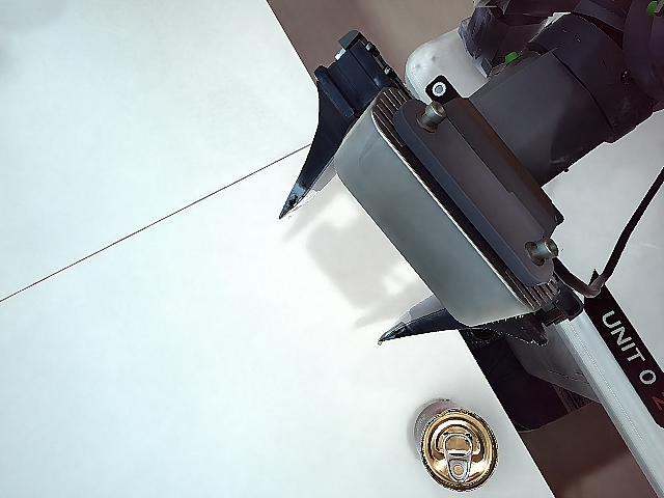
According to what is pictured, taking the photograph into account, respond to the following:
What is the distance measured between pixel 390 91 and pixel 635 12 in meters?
0.09

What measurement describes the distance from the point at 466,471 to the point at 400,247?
0.772 ft

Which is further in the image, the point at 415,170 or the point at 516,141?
the point at 516,141

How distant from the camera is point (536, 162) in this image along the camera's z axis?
15.8cm

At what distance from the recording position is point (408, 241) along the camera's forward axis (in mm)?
114

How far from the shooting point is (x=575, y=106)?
14.6cm

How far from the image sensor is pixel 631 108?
145 mm

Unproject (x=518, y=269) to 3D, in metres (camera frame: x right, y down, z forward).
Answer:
(0.049, 0.005, 0.102)

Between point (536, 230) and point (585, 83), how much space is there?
0.07 meters

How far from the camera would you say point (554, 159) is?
0.520 ft

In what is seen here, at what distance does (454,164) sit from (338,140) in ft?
0.30

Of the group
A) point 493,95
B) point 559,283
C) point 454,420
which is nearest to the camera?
point 493,95

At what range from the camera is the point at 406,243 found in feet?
0.38

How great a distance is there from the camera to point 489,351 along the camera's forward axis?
903 mm

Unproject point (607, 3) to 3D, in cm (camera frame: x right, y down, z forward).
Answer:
(10.0, -8.9, 14.1)

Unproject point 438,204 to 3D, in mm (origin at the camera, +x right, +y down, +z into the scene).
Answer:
(28, -12, 102)

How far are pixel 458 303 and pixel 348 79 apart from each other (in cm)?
11.3

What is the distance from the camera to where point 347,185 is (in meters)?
0.12

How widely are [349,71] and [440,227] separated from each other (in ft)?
0.33

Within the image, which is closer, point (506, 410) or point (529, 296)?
point (529, 296)

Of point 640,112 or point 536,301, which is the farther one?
point 640,112

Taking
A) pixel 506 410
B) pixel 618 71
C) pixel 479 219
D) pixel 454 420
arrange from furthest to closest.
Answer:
pixel 506 410 > pixel 454 420 > pixel 618 71 > pixel 479 219

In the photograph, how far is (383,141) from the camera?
10.3 centimetres
